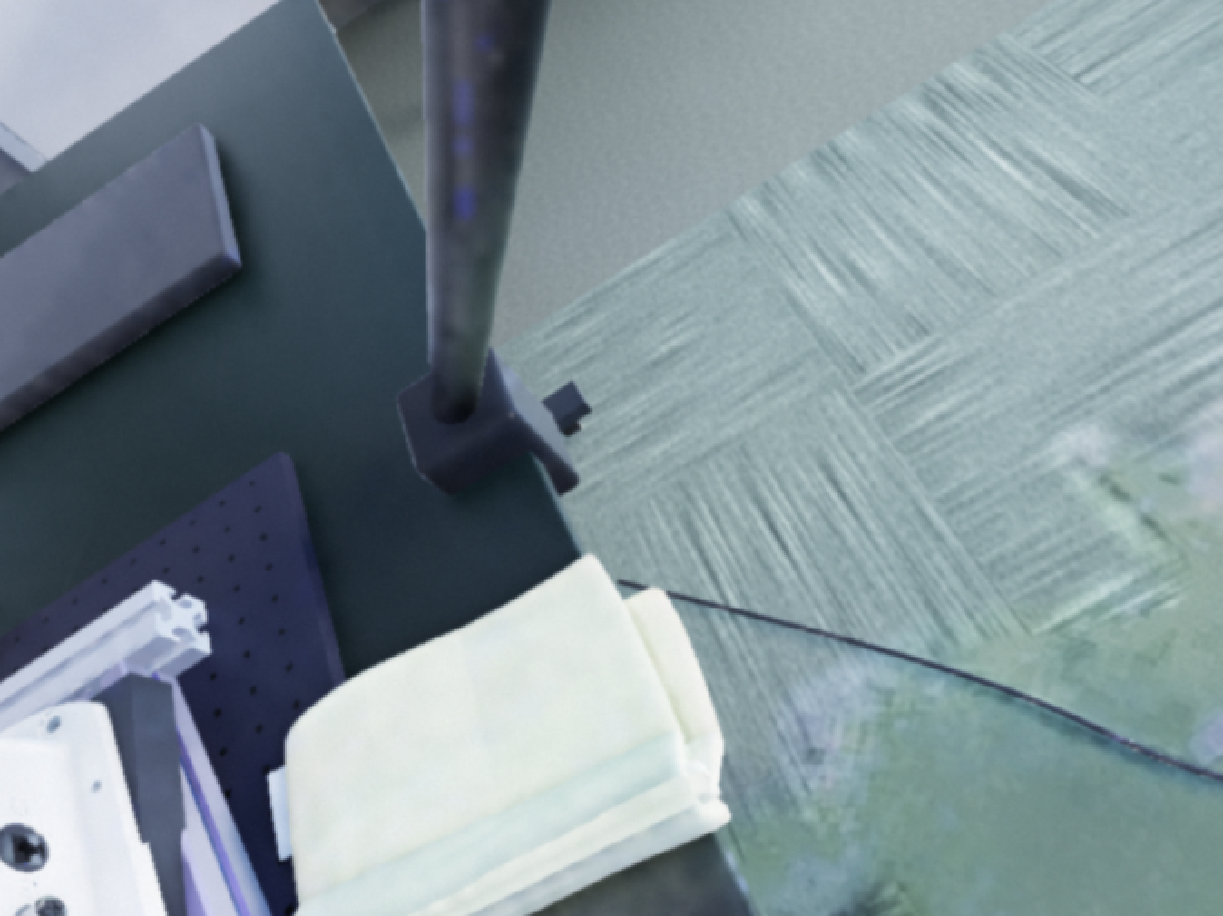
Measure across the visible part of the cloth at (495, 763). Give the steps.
Physical span ≈ 21.1 cm
Edge pixels: (292, 858), (700, 669)
Span in pixels = √((700 - 292)² + (858 - 669)²) = 450 px
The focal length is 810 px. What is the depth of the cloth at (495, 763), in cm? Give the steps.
Depth = focal length × physical span / span in pixels = 810 × 21.1 / 450 = 38.0 cm
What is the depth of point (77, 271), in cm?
77.1
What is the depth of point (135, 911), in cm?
34.1
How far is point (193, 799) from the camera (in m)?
0.412
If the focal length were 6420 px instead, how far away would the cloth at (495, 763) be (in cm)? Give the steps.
Depth = focal length × physical span / span in pixels = 6420 × 21.1 / 450 = 301.0 cm
